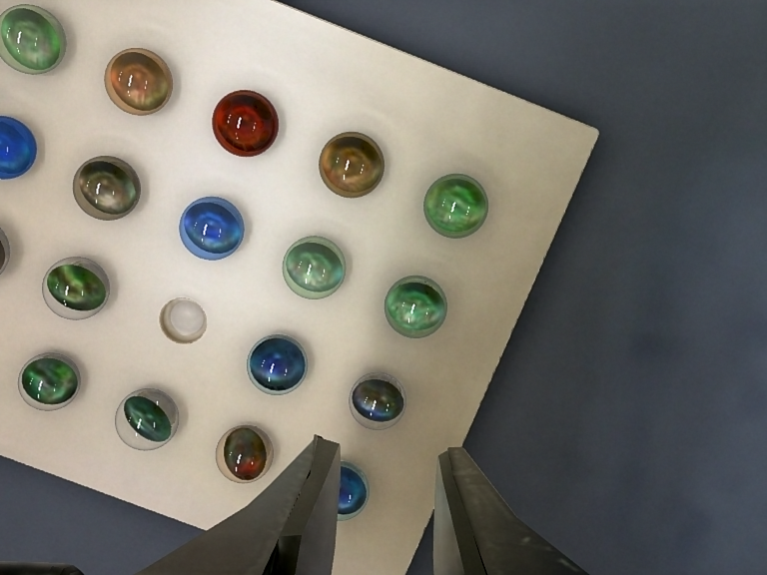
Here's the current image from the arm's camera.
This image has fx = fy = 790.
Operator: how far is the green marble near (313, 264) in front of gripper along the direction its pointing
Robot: Approx. 1.7 inches.
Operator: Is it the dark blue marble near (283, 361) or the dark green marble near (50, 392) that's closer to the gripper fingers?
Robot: The dark blue marble.
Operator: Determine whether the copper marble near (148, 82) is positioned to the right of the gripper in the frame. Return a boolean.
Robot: False
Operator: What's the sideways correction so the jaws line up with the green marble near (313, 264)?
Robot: Left by 0.7 inches.
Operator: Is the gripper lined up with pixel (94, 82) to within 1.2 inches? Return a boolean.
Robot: False
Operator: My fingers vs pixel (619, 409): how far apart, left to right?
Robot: Right by 2.2 inches.
